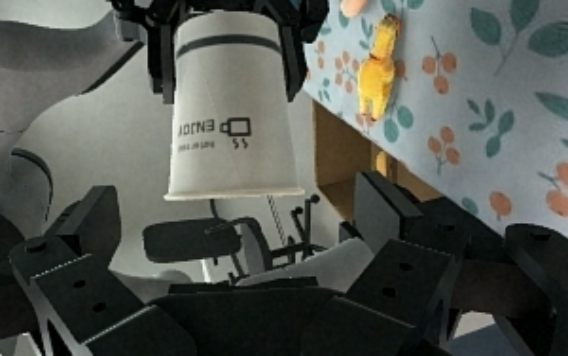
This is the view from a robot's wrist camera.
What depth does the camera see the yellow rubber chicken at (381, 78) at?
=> 20.8 in
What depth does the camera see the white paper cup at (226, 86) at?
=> 6.9 in
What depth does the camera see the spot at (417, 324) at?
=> 2.7 in
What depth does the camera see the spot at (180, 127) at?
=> 7.2 in
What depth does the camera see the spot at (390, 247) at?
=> 3.5 in
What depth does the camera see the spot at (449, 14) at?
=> 17.1 in
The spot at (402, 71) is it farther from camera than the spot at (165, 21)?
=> Yes
